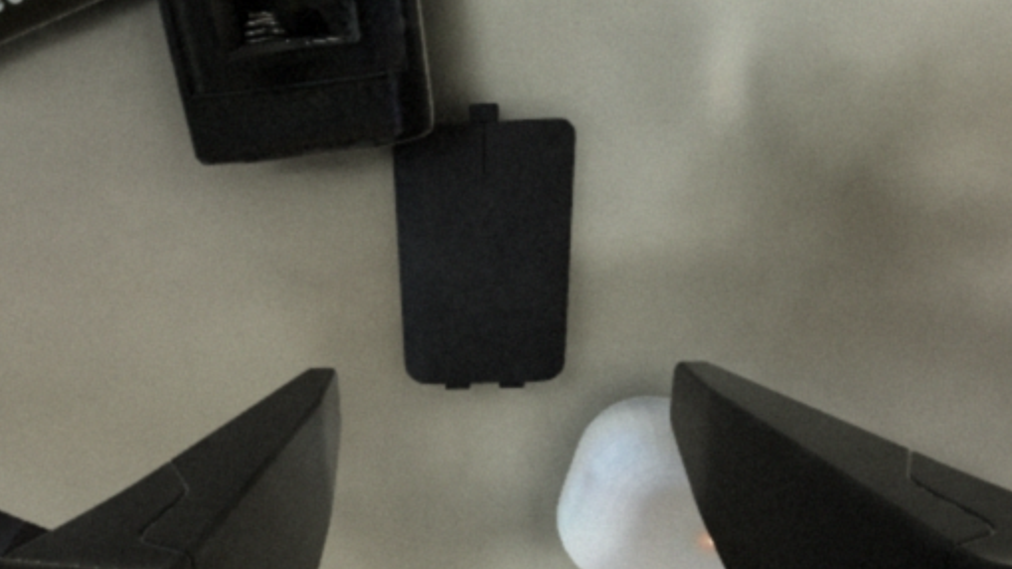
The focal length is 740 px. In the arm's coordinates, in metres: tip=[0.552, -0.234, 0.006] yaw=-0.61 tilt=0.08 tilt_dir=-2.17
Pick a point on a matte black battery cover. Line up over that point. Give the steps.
Matte black battery cover: pixel (456, 267)
Going straight down, the gripper lands at: (484, 273)
Offset right in the image ≈ -0.006 m
Offset up in the image ≈ 0.002 m
Image right, in the arm's axes = (cos(yaw), sin(yaw)) = (cos(-0.61), sin(-0.61)) = (0.820, -0.573)
Image up, in the arm's axes = (-sin(yaw), cos(yaw)) = (0.573, 0.820)
Move = offset right * image right + offset up * image up = -0.006 * (0.820, -0.573) + 0.002 * (0.573, 0.820) = (-0.004, 0.005) m
Target = tip + move = (0.552, -0.234) + (-0.004, 0.005) = (0.548, -0.229) m
Distance to move = sqrt((-0.004)^2 + 0.005^2) = 0.006 m
Already lined up (within 0.02 m)? 0.006 < 0.02, so yes
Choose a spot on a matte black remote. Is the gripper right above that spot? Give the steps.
Matte black remote: pixel (271, 24)
Going straight down, the gripper lands at: (484, 273)
Offset right in the image ≈ -0.036 m
Offset up in the image ≈ 0.050 m
Image right, in the arm's axes = (cos(yaw), sin(yaw)) = (cos(-0.61), sin(-0.61)) = (0.820, -0.573)
Image up, in the arm's axes = (-sin(yaw), cos(yaw)) = (0.573, 0.820)
Move = offset right * image right + offset up * image up = -0.036 * (0.820, -0.573) + 0.050 * (0.573, 0.820) = (-0.001, 0.062) m
Target = tip + move = (0.552, -0.234) + (-0.001, 0.062) = (0.551, -0.172) m
Distance to move = sqrt((-0.001)^2 + 0.062^2) = 0.062 m
Lined up (within 0.02 m)? 0.062 >= 0.02, so no
